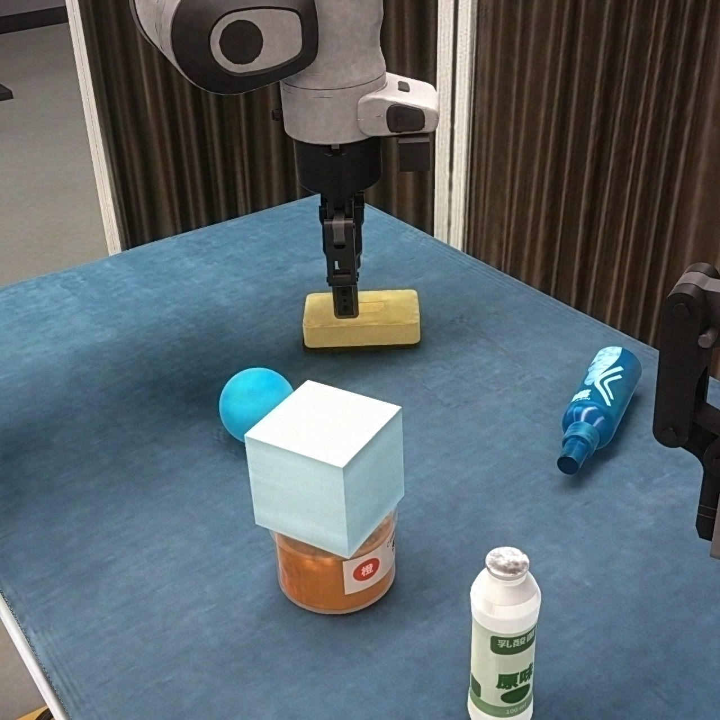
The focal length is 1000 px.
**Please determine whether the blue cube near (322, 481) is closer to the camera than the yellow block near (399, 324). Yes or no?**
Yes

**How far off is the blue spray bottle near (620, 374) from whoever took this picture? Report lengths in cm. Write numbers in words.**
Eighty-one centimetres

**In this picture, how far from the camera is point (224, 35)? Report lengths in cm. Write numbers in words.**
Seventy-two centimetres

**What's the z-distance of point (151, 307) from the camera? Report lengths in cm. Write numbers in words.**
One hundred four centimetres

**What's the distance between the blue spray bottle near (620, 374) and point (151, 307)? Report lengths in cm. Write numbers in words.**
Forty-nine centimetres

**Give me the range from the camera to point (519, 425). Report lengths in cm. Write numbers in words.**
Eighty-three centimetres

